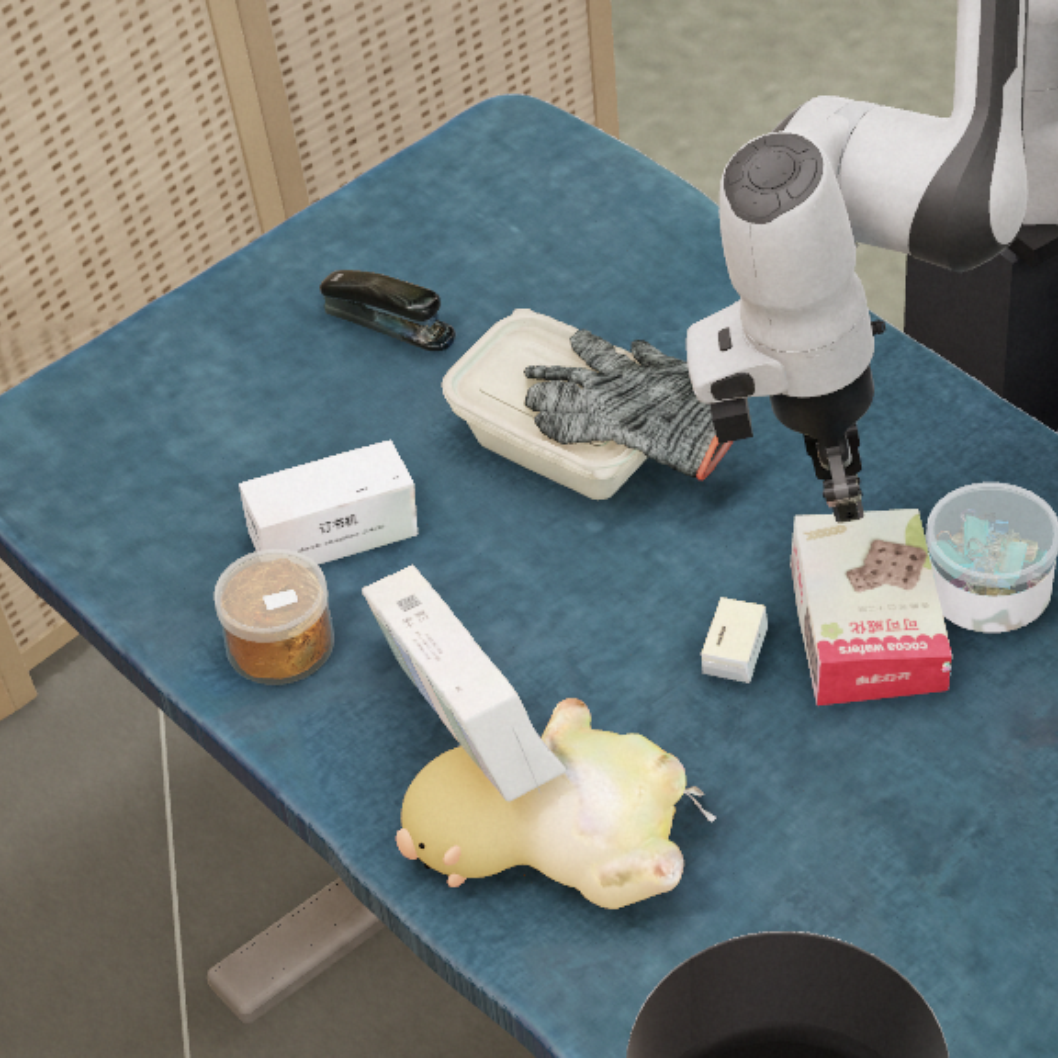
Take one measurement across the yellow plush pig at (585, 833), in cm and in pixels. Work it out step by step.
Actual span ≈ 19.4 cm
Edge pixels: (446, 752), (675, 886)
Span in pixels = √((675 - 446)² + (886 - 752)²) = 265 px
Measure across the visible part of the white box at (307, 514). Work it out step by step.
Actual span ≈ 13.7 cm
Edge pixels: (249, 532), (413, 484)
Span in pixels = √((413 - 249)² + (532 - 484)²) = 171 px
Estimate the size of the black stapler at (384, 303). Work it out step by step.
Actual span ≈ 12.0 cm
Edge pixels: (323, 281), (453, 329)
Span in pixels = √((453 - 323)² + (329 - 281)²) = 139 px
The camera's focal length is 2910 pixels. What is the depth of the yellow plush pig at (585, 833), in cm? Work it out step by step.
Distance from the camera = focal length × actual span / span in pixels = 2910 × 19.4 / 265 = 213.0 cm
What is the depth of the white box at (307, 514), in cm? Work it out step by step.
Distance from the camera = focal length × actual span / span in pixels = 2910 × 13.7 / 171 = 233.1 cm
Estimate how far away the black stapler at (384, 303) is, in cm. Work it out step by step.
Distance from the camera = focal length × actual span / span in pixels = 2910 × 12.0 / 139 = 251.2 cm
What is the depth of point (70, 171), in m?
2.88
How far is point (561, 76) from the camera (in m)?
3.34
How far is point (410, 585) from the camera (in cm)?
219.8
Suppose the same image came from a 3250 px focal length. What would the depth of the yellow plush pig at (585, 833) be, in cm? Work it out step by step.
Distance from the camera = focal length × actual span / span in pixels = 3250 × 19.4 / 265 = 237.9 cm
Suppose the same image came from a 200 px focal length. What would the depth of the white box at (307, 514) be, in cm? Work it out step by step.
Distance from the camera = focal length × actual span / span in pixels = 200 × 13.7 / 171 = 16.0 cm
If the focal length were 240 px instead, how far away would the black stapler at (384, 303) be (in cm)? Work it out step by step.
Distance from the camera = focal length × actual span / span in pixels = 240 × 12.0 / 139 = 20.7 cm
